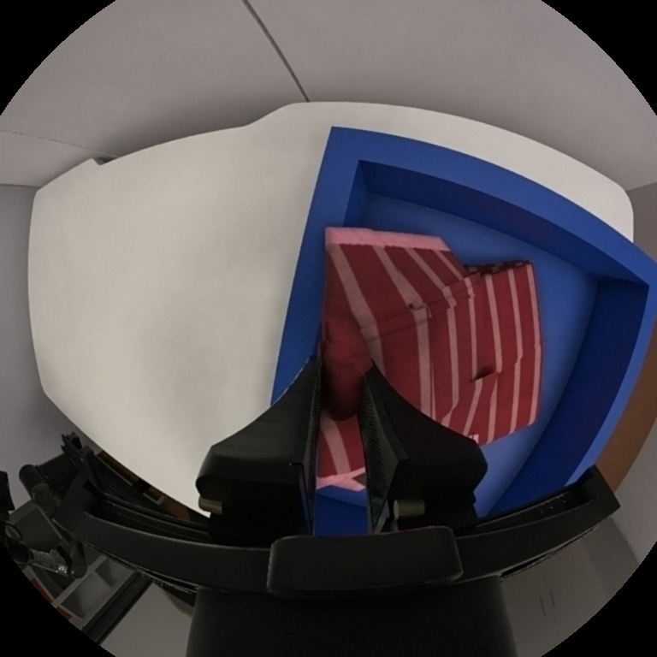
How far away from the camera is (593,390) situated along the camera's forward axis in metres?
0.152

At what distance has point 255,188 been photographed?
23.0 cm

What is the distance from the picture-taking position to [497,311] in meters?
0.173

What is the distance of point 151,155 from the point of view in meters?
0.248

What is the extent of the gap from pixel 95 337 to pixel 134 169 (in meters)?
0.276

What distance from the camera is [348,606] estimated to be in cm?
2.0

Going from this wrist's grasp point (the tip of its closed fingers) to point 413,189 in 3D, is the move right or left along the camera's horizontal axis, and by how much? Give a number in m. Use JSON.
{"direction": "right", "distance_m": 0.055}

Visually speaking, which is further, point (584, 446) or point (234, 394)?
point (234, 394)

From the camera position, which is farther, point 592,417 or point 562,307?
point 562,307

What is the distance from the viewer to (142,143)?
0.292 meters

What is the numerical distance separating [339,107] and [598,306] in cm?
31.4

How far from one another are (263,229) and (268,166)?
6.5 cm

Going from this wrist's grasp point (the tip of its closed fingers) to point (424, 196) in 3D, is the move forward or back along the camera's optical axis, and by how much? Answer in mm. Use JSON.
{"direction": "forward", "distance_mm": 55}

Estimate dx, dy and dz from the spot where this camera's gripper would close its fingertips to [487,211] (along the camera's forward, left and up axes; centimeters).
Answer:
(3.7, -10.7, 10.0)

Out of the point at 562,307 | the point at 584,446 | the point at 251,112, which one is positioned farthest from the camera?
the point at 251,112

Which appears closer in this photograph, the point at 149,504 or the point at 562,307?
the point at 562,307

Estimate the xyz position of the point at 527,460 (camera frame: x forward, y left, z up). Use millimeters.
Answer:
(216, -220, -146)

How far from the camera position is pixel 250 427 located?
62mm

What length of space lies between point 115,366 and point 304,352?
36.6 centimetres

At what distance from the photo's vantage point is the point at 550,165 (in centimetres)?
16.2

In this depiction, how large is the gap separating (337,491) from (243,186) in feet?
1.137

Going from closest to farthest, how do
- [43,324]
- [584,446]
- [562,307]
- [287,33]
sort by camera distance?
[287,33] < [584,446] < [562,307] < [43,324]

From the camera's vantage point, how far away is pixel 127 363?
0.320 meters

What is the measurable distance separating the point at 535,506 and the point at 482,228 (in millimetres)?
207

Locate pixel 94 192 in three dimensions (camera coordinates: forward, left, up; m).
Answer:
(0.283, 0.384, 0.224)

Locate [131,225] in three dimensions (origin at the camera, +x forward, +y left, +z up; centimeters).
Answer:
(27.3, 26.2, 13.7)

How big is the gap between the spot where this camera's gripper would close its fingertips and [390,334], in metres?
0.028
